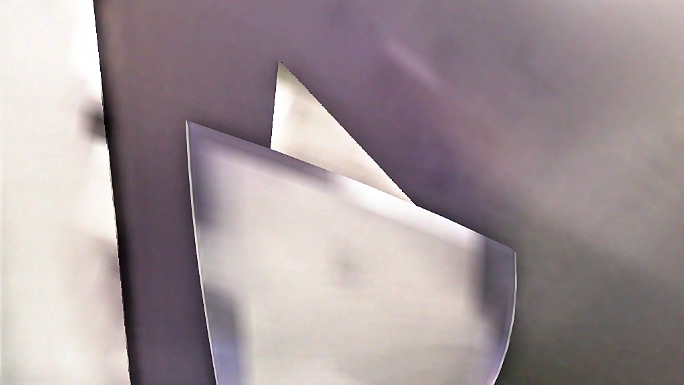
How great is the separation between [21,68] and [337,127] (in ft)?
0.185

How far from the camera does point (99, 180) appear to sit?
0.093 meters

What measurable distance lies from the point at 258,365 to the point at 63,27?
0.254 feet

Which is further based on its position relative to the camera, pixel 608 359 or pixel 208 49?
pixel 608 359

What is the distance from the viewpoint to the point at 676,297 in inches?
4.15

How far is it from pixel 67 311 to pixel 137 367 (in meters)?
0.022

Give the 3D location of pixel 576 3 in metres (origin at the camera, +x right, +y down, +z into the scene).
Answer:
(0.040, -0.032, 0.082)

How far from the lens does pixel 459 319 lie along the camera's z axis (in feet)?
0.336

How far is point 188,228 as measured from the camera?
101 mm

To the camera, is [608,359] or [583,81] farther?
[608,359]

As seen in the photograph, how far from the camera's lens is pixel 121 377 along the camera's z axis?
113 millimetres

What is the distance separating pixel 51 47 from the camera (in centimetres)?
8.3

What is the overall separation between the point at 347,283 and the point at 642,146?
0.206 ft

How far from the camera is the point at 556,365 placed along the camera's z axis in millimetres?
114

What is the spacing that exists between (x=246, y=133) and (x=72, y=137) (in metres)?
0.032

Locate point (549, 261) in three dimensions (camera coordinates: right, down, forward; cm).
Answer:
(4.4, 1.5, 10.2)

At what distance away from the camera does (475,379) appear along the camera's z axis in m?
0.109

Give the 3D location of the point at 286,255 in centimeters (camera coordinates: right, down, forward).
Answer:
(-1.1, 1.3, 9.7)

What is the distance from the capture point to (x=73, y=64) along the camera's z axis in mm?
84

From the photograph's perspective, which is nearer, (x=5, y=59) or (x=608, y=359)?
(x=5, y=59)

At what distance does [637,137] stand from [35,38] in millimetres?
110
